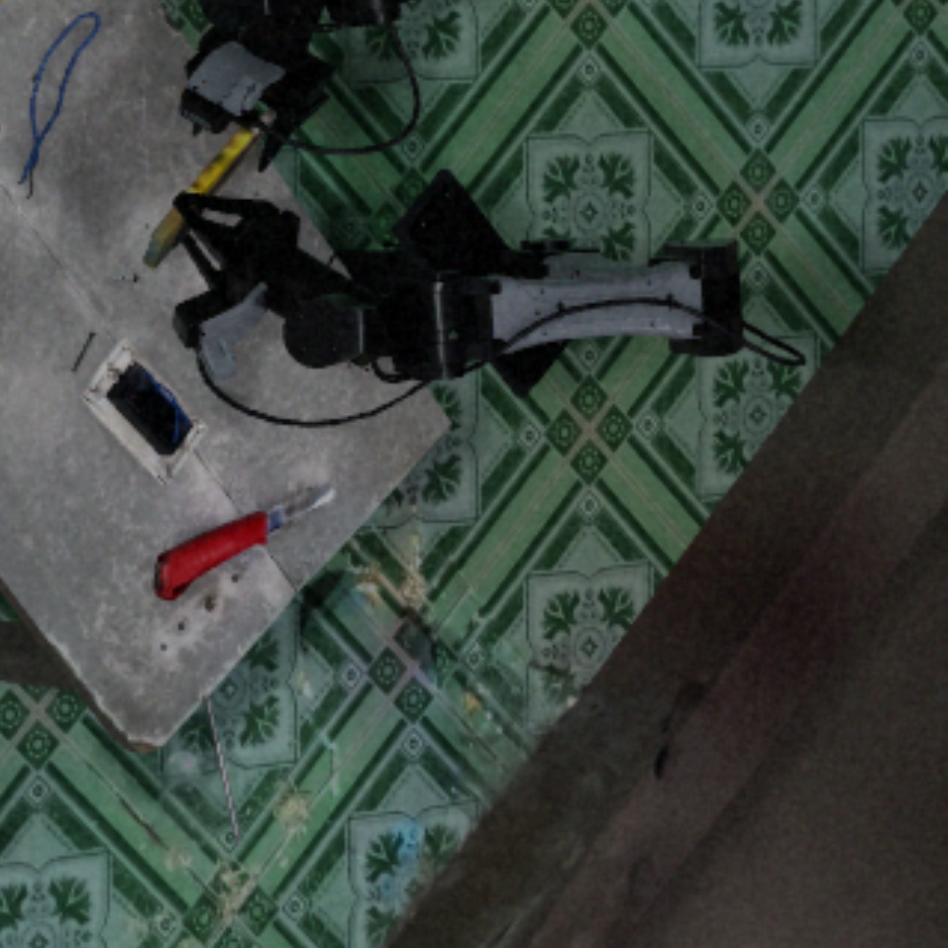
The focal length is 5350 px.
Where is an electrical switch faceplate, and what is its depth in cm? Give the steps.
Pixel: (158, 426)
Endpoints: (116, 437), (170, 386)
Apparent span = sqrt((170 - 116)^2 + (437 - 386)^2) = 74 px
Physical span: about 6.4 cm
Depth = focal length * physical span / apparent span = 5350 * 6.4 / 74 = 462.7 cm
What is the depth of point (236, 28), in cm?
429.1
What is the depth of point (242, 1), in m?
4.281
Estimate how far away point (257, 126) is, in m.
4.336
